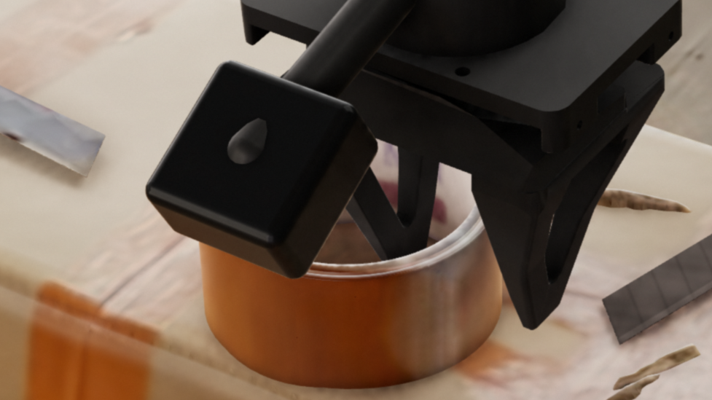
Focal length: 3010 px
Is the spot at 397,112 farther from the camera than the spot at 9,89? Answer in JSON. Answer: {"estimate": false}
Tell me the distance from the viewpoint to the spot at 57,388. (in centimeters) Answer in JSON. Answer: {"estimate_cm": 90.3}
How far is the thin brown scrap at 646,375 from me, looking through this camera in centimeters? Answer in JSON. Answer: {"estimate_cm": 86.1}
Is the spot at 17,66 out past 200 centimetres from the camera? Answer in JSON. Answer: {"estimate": false}
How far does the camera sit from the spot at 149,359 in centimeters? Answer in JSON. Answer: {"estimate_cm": 87.9}
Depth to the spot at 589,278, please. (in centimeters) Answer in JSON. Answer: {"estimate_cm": 89.8}
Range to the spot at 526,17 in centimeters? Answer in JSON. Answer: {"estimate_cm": 76.7}
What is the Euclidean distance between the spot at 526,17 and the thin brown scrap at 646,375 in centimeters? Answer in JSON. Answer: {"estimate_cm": 14.0}
